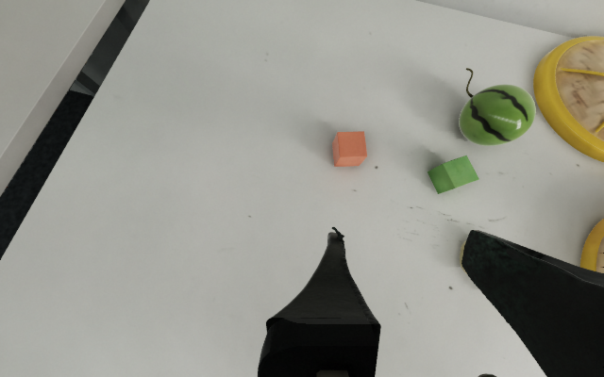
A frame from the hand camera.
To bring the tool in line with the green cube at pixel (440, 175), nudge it right.
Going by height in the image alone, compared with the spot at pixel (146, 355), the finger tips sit higher.
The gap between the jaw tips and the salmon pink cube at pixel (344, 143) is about 0.187 m.
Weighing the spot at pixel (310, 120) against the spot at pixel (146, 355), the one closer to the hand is the spot at pixel (310, 120).
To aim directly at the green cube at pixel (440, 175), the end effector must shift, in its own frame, down.
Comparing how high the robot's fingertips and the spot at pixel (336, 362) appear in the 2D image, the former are higher.
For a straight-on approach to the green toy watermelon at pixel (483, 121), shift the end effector 0.166 m right and 0.052 m up.
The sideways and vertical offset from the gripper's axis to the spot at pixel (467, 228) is 0.162 m right and 0.083 m down.
